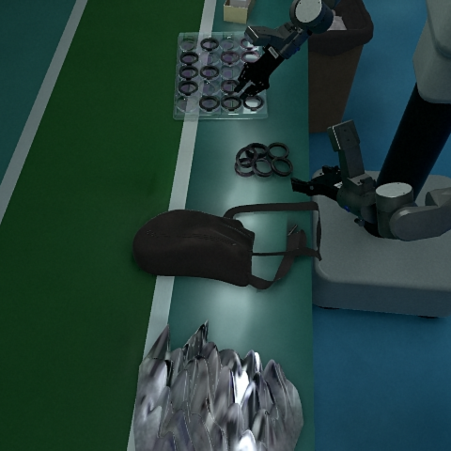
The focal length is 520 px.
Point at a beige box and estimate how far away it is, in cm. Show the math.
Location: (229, 13)
Edge pixels: (223, 11), (251, 11)
Span in the image = 251 - 223 = 28 px
True span ~ 9.3 cm
Depth = focal length * true span / span in the image = 520 * 9.3 / 28 = 172.7 cm
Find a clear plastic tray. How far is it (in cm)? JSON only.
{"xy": [184, 45], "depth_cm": 161.4}
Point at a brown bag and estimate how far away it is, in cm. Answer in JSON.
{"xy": [198, 245], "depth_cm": 111.8}
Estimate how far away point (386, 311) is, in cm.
179.0
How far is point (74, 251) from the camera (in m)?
1.21
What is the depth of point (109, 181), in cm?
132.0
